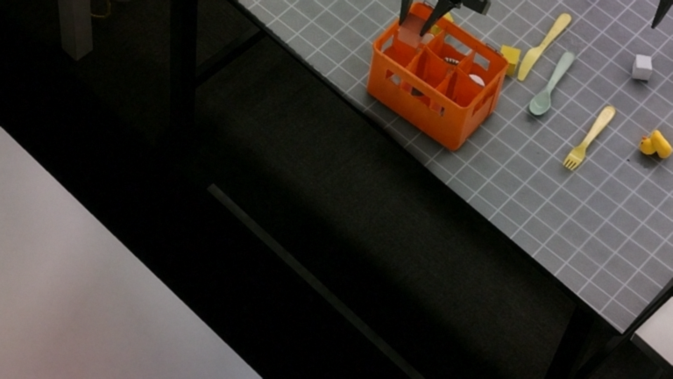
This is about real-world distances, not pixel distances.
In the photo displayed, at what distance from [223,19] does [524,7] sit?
1028mm

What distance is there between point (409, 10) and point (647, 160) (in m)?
0.476

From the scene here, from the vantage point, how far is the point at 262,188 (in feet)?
11.937

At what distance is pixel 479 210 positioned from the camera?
2.797 m

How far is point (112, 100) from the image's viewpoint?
3723mm

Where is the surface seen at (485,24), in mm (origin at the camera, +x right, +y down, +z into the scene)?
(264, -292, 2999)

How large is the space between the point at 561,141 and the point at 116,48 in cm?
128.6

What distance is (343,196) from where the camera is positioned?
364.5 centimetres

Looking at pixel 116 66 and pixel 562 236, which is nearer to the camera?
pixel 562 236

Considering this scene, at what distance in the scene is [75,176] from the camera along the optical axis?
3613mm

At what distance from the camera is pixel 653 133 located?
112.65 inches

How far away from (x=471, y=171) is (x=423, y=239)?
30.93 inches

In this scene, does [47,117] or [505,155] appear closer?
[505,155]

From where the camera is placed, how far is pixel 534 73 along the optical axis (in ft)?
9.683

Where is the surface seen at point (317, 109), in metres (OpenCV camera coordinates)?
(-0.042, -0.177, 3.758)

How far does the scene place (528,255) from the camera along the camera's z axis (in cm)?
276.5

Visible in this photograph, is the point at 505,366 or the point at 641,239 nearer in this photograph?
the point at 641,239

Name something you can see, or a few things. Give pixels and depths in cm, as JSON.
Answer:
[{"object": "orange cutlery holder", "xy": [454, 129], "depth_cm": 279.5}, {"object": "white block", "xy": [640, 64], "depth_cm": 294.1}, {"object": "yellow fork", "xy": [608, 113], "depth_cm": 291.3}, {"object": "yellow rubber duck", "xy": [664, 149], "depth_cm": 285.1}, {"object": "yellow knife", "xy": [550, 37], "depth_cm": 298.8}, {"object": "green spoon", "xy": [541, 101], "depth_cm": 291.6}]
